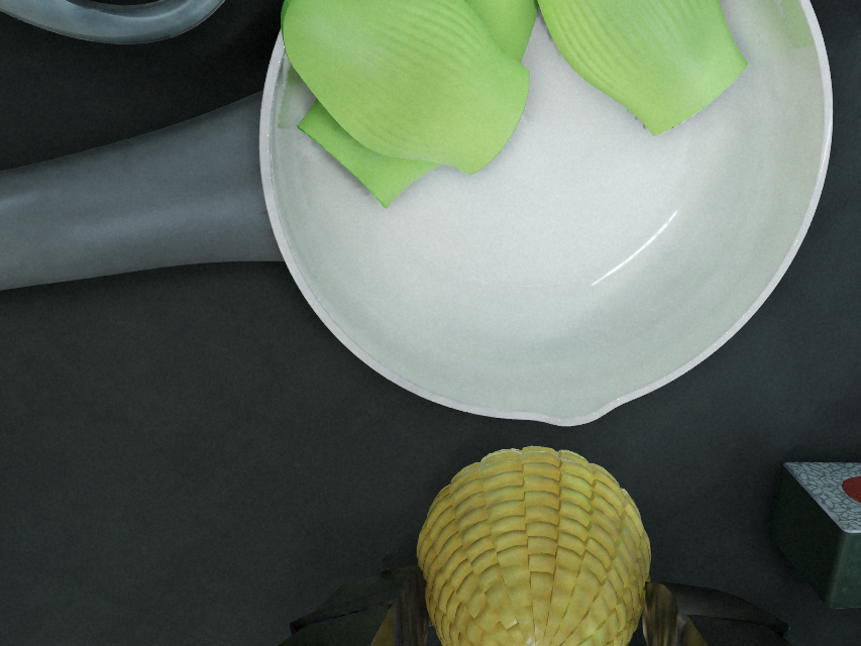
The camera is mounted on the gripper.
### After going 12 centimetres forward, am I still short of the green leaf @ (441,79)?
No

### side-to-side offset of the green leaf @ (441,79) from fingertips
Answer in a sentence.
The side-to-side move that centers the gripper on the green leaf @ (441,79) is 1.7 centimetres left.

### As viewed from the wrist camera, by how much is the green leaf @ (441,79) above or below the gripper's line? Answer in a sentence.
To bring the jaws onto the green leaf @ (441,79) vertically in the wrist view, the gripper should travel 8.4 centimetres up.

